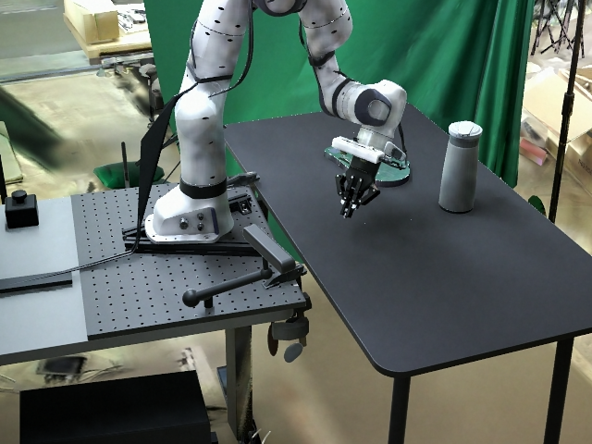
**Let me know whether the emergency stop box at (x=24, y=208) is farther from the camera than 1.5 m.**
yes

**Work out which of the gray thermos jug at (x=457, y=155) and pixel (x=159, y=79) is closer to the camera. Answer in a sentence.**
In this photo, of the gray thermos jug at (x=457, y=155) and pixel (x=159, y=79), the one closer to the camera is the gray thermos jug at (x=457, y=155).

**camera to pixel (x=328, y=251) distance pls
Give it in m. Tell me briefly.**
Measured from the camera, pixel (x=328, y=251) is 2.20 m away.

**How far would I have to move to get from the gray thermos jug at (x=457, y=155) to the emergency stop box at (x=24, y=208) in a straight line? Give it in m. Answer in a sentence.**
The straight-line distance between the gray thermos jug at (x=457, y=155) and the emergency stop box at (x=24, y=208) is 1.14 m.

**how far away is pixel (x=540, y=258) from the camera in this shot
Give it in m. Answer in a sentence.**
The estimated depth of pixel (x=540, y=258) from the camera is 2.19 m.

